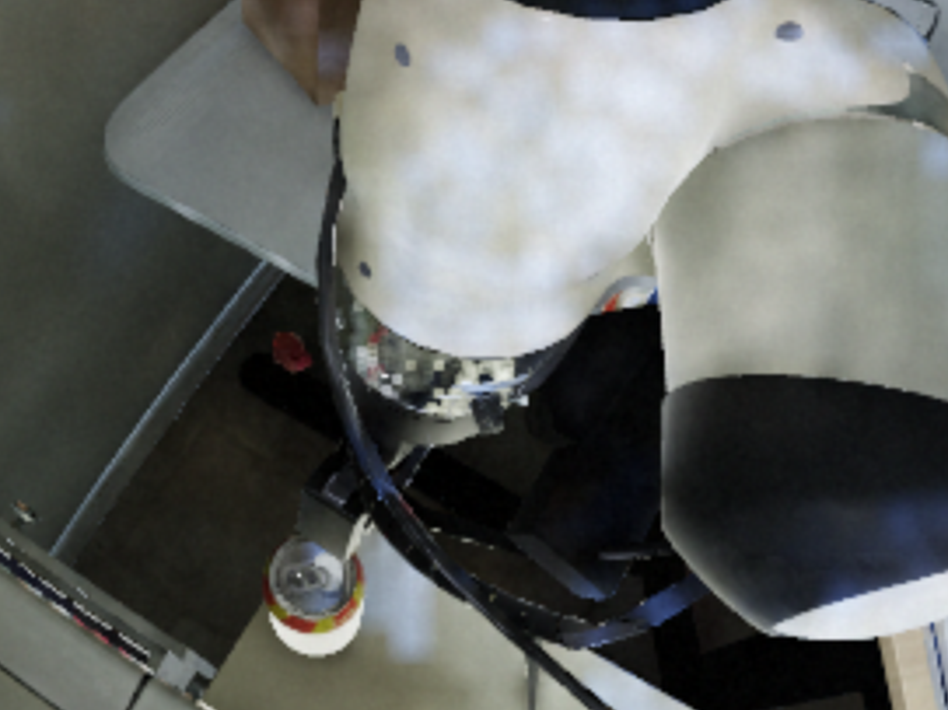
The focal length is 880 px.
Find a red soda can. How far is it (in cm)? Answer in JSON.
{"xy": [313, 624], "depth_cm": 51.9}
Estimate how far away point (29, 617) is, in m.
0.490
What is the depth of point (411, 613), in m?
0.649
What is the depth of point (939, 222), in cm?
17.7
